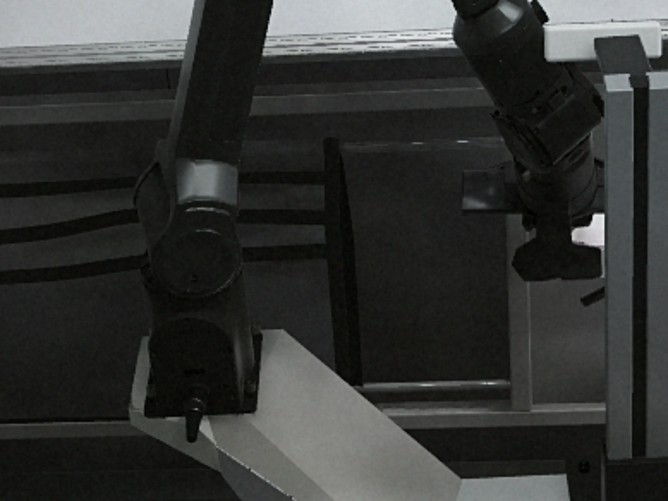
1. I'd like the distance from the camera to the spot at (380, 131).
2.15 m
2. Depth check: which is nearer the camera, the spot at (227, 42) or the spot at (591, 314)?
the spot at (227, 42)
3. How far does the spot at (57, 206) lie from the point of view of this shot?
1.81 m
4. I need to know if the spot at (100, 182) is closer than 3.8 m to the camera. Yes or no?
yes
5. Judging from the image, how far is the spot at (546, 479) from the spot at (57, 206)?
0.59 m
6. What is the depth value of the spot at (546, 479)?
1.42 m
7. what's the real distance the spot at (86, 443) to the spot at (227, 42)
1.16 m
8. Any idea how far the spot at (100, 182) is from the spot at (591, 314)?
0.46 m
